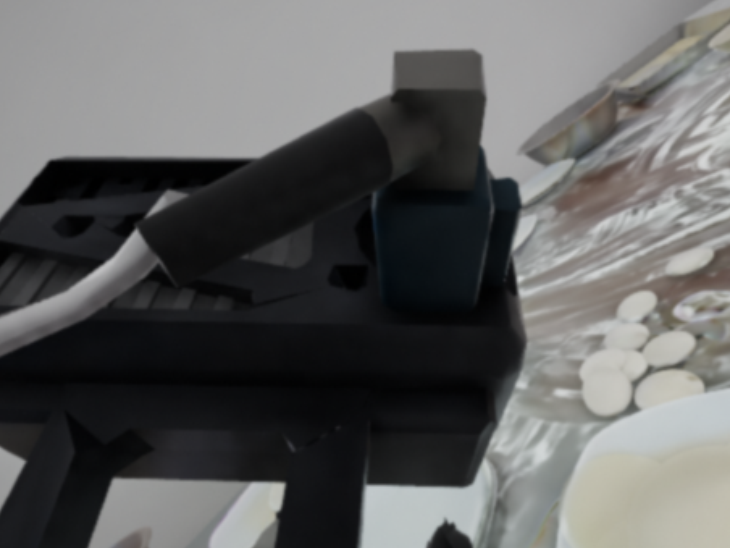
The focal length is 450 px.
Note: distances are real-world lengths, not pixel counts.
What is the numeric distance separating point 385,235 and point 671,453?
32.3 centimetres

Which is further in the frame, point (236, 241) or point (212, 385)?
point (212, 385)

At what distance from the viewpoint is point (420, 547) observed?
339 millimetres

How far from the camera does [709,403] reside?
0.265 metres

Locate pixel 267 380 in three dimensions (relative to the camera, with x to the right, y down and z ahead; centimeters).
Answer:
(-1.0, 1.1, 4.9)

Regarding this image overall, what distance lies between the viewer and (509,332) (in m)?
0.044

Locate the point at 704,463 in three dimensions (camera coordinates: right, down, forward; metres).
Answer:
(0.205, 0.113, 0.246)

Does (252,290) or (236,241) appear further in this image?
(252,290)

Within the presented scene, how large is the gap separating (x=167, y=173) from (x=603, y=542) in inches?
12.07

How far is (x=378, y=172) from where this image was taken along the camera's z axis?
0.101 feet

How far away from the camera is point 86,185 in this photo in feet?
0.223

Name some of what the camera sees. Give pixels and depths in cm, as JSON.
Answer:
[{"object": "steel bowl", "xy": [561, 136], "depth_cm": 100.1}]

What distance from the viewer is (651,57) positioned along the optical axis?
1336 mm

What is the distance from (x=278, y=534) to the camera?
1.51 inches

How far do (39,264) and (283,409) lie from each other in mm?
36

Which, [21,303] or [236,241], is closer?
[236,241]

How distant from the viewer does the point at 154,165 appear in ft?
0.216

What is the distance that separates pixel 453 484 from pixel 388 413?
2.0cm
